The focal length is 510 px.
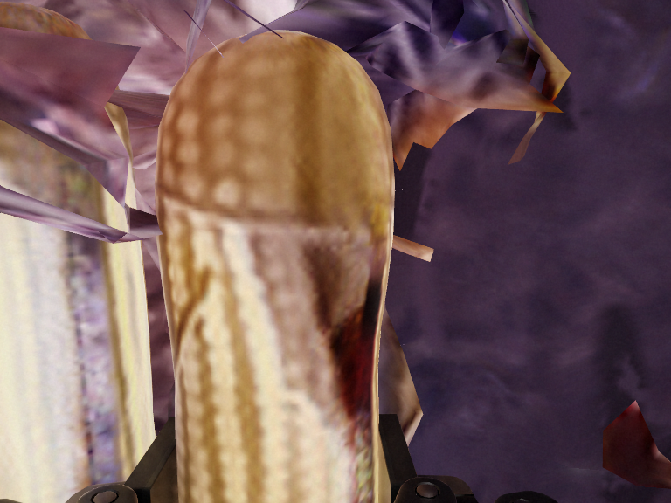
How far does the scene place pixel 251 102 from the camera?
0.336 feet

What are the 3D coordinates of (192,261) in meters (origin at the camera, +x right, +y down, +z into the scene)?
(-0.030, 0.002, 0.109)

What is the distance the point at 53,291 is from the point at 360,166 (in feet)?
0.271

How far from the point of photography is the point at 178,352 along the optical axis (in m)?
0.119

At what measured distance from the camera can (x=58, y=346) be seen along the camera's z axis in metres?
0.130

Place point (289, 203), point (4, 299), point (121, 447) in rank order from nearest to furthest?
point (289, 203)
point (4, 299)
point (121, 447)

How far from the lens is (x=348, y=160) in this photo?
10.6cm

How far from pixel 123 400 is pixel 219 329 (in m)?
0.055

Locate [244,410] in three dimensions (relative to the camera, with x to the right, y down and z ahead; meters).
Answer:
(-0.020, 0.036, 0.115)

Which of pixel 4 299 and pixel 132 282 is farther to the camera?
pixel 132 282

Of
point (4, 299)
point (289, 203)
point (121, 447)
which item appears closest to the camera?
point (289, 203)

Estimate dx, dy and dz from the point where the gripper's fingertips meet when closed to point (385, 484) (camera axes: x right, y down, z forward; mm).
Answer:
(27, -1, -32)

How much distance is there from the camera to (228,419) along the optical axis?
0.381ft

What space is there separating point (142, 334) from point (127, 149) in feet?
0.178

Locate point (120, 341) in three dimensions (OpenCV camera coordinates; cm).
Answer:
(-6.0, 2.5, 14.2)

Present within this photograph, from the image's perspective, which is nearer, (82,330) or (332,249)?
(332,249)

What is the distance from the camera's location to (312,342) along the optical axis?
0.113 metres

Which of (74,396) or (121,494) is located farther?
(74,396)

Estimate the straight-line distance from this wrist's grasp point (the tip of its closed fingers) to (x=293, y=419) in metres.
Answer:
0.044

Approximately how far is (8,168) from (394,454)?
0.115 m

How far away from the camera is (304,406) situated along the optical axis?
0.381 feet

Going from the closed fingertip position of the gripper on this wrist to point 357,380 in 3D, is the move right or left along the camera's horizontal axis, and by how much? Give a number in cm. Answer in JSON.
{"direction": "right", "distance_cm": 2.0}

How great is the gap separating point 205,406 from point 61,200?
62 millimetres

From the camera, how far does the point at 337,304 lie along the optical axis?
112 millimetres

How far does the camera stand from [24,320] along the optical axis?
4.95 inches

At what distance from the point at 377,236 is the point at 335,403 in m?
0.040
